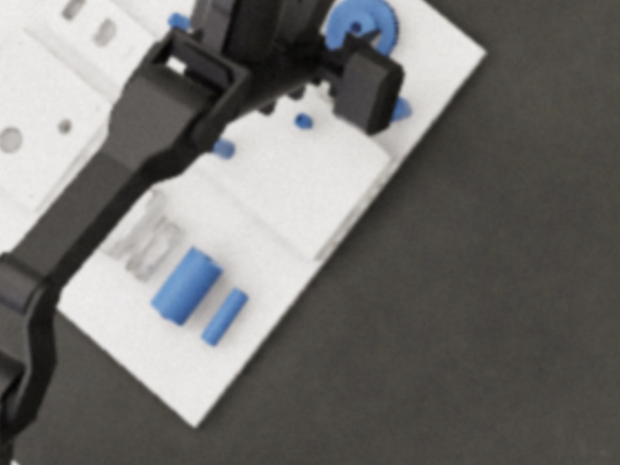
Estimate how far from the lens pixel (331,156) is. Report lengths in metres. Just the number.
4.43
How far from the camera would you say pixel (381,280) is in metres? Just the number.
4.42
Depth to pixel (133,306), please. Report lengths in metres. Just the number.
4.49
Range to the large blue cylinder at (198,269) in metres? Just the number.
4.44
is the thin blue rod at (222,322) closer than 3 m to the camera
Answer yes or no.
No
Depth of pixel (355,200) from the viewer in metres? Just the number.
4.42
